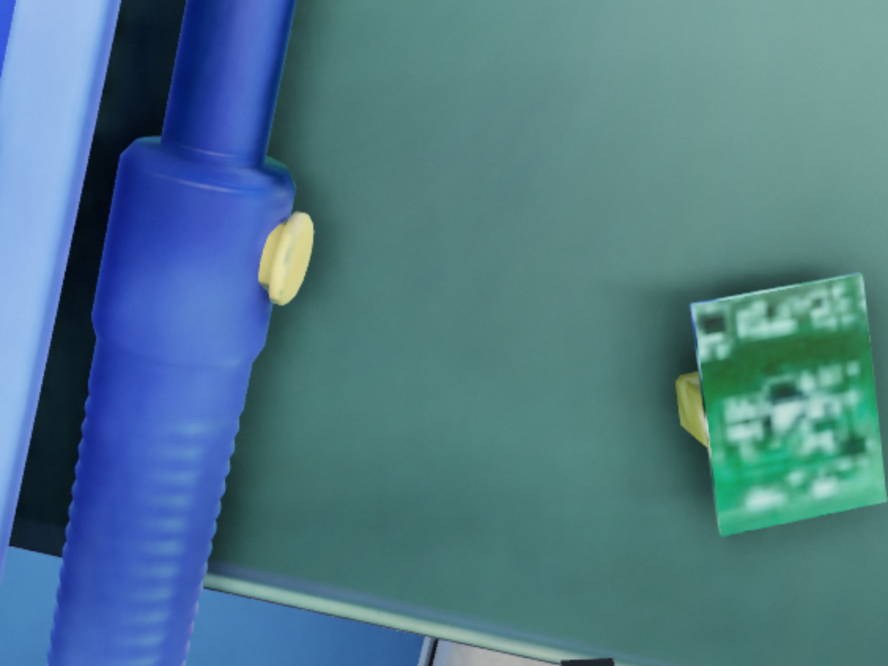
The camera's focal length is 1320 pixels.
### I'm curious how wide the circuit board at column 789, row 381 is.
4 cm

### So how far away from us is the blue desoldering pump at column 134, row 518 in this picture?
25 cm

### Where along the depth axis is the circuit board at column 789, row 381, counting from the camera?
26 cm

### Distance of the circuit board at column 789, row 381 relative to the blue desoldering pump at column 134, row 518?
13 cm

